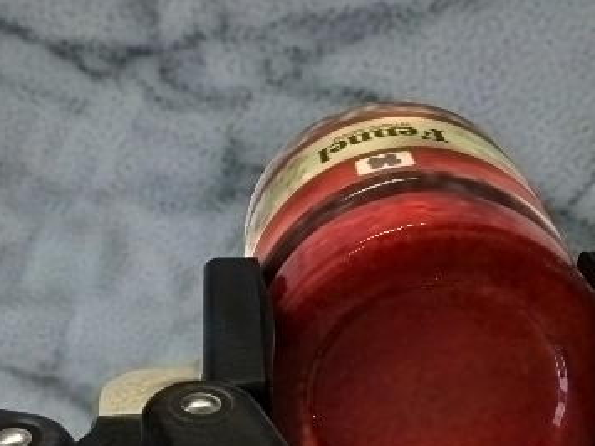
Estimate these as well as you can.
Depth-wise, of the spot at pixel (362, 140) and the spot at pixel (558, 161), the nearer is the spot at pixel (362, 140).
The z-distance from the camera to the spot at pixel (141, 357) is 0.288 metres.
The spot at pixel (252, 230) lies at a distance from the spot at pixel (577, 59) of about 0.115 metres.
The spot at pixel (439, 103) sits 0.274 metres from the camera.
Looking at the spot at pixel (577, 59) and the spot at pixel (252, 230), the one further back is the spot at pixel (577, 59).
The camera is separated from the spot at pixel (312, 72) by 0.269 metres.
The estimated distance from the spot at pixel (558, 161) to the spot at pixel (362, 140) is 0.114 metres.
